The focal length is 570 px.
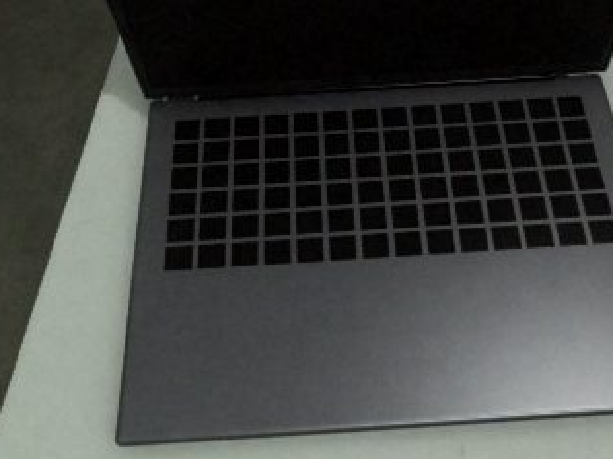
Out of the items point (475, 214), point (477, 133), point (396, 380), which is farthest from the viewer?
point (477, 133)

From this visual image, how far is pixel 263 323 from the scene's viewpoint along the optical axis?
0.324 meters

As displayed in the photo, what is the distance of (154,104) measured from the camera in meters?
0.391

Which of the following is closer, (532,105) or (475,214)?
(475,214)

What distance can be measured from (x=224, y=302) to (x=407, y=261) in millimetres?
108

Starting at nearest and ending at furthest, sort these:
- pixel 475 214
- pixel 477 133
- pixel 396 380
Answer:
pixel 396 380
pixel 475 214
pixel 477 133

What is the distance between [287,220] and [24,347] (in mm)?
170

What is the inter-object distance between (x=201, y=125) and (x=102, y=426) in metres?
0.191

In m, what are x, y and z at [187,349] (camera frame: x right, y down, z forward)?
(-0.065, 0.066, 0.323)

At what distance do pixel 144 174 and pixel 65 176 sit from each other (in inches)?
39.17

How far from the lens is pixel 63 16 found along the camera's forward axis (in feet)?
4.778

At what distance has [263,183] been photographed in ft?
1.179

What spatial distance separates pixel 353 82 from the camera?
1.220ft

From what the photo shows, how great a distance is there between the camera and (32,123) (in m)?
1.334

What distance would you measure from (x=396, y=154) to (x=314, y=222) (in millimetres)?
69

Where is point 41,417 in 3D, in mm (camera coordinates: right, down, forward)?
(-145, 104, 331)

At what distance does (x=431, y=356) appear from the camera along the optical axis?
12.11 inches

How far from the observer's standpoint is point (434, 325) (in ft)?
1.031

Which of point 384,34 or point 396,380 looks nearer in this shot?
point 396,380

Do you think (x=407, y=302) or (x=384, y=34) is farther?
(x=384, y=34)

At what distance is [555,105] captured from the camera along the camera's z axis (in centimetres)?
36.2

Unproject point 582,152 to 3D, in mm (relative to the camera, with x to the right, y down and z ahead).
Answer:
(176, -49, 346)

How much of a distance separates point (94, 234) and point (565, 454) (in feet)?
1.004
